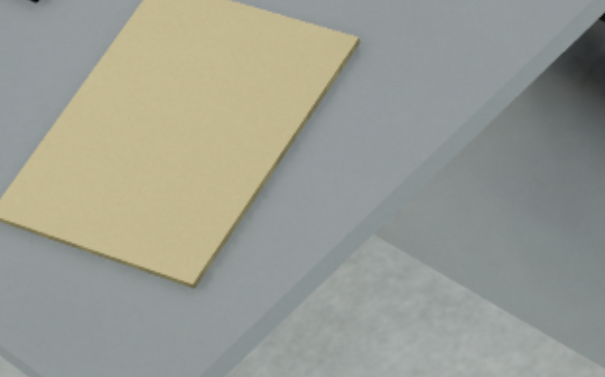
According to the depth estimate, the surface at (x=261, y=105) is 2.74 meters from the camera.
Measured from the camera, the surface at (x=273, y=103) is 2.74 meters away.
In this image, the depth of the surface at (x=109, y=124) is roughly 2.77 meters.
